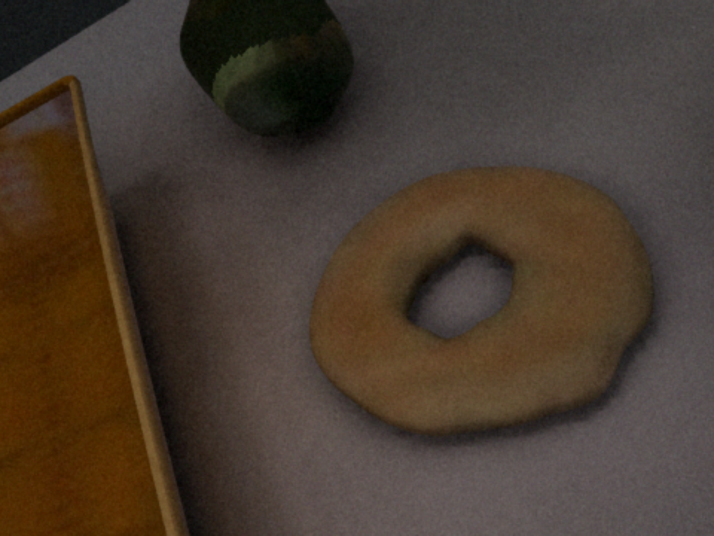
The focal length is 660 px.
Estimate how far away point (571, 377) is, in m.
0.187
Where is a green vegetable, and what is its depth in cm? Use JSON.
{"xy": [258, 64], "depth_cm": 24.4}
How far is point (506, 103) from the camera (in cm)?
26.5
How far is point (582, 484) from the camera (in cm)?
18.7
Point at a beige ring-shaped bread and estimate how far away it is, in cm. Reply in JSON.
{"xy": [360, 350], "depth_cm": 20.8}
